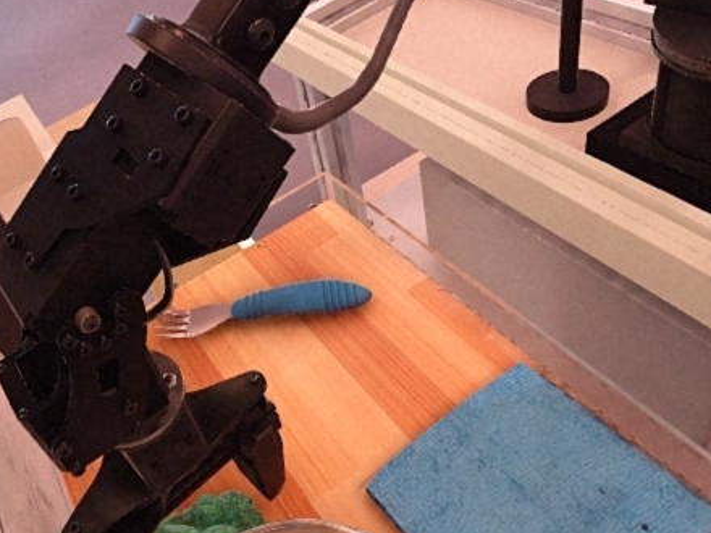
Point (548, 414) and the fork at (269, 299) differ in depth, and the closer of them is point (548, 414).
From where the picture was taken, the blue cloth at (521, 490) is about 13.7 inches away.
In camera coordinates, point (311, 354) has a depth of 16.6 inches.
Point (490, 360) has a depth from the camera of 15.9 inches.
